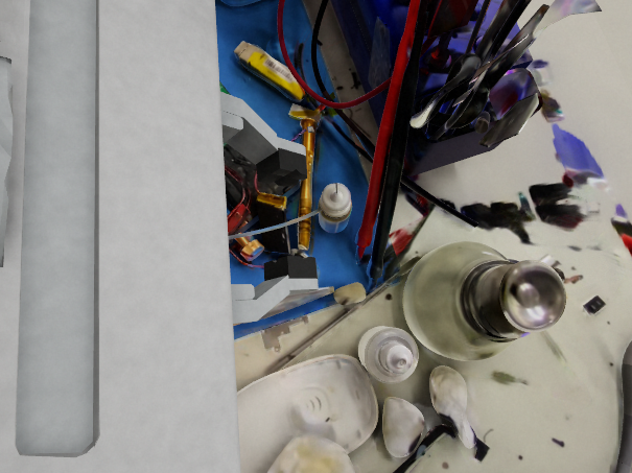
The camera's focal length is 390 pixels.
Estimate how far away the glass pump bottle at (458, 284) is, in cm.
25.6
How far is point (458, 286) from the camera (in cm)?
22.0
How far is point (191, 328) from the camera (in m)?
0.117
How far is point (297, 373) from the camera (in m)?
0.264
